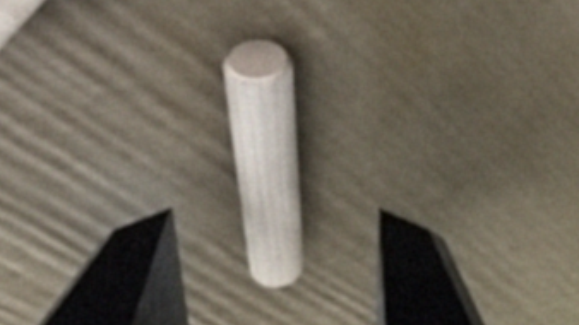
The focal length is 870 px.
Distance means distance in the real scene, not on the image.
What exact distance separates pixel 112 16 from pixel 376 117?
41 millimetres

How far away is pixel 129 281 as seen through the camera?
0.360 feet

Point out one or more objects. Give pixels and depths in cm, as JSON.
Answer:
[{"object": "thin wooden peg", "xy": [256, 129], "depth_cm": 12.2}]

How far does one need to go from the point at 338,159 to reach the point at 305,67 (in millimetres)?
20

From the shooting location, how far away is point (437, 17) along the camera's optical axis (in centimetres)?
11.8

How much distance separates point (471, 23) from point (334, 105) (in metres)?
0.024

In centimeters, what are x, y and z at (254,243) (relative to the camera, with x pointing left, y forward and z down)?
(0.6, 14.2, 1.3)

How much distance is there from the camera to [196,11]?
11.9 cm

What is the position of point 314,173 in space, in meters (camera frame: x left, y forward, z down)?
(-0.004, 0.142, 0.002)

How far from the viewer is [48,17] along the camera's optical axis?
121mm

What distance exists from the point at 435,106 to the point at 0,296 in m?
0.094

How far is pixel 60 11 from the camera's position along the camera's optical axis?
12.0 centimetres

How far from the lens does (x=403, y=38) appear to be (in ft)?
0.397

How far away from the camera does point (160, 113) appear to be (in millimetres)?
134

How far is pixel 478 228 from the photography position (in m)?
0.151
